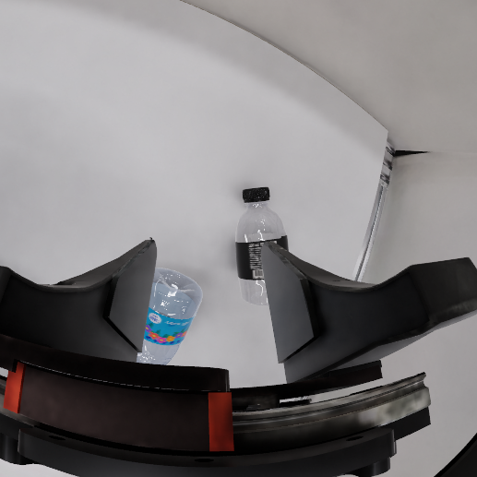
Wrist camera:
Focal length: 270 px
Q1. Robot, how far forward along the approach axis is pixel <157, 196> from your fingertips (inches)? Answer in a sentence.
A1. Counting only the direction the gripper points, pixel <157, 196> is ahead of the jaw tips by 4.9 inches.

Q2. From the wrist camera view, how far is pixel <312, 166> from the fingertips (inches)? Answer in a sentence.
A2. Measured at the fingertips, my distance to pixel <312, 166> is 10.7 inches.

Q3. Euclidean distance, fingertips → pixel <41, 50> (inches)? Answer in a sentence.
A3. The gap between the jaw tips and pixel <41, 50> is about 11.9 inches.

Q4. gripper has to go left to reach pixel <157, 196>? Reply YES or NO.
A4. YES

